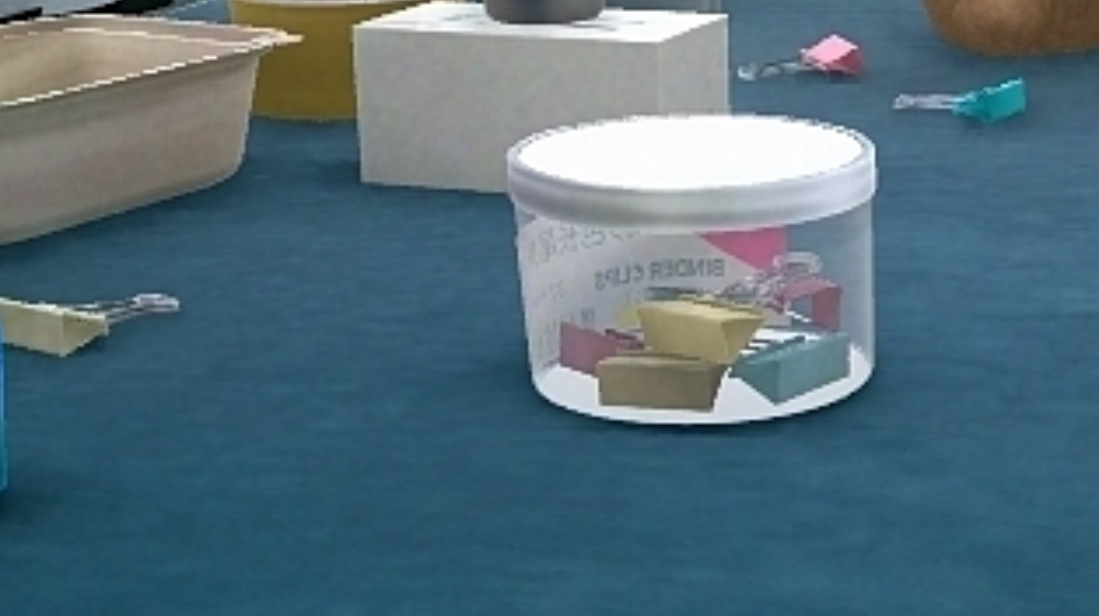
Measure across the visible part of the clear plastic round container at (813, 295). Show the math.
Physical span ~ 9.5 cm
Edges: (525, 317), (874, 310)
Apparent span = sqrt((874 - 525)**2 + (317 - 310)**2) = 349 px
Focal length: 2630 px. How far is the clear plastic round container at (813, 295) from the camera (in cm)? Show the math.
Distance = focal length * physical span / apparent span = 2630 * 9.5 / 349 = 71.6 cm
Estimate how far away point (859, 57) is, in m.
1.189
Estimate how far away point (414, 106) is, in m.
0.973
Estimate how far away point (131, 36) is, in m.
1.034
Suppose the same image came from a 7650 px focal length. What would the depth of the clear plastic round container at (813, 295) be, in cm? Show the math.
Distance = focal length * physical span / apparent span = 7650 * 9.5 / 349 = 208.2 cm
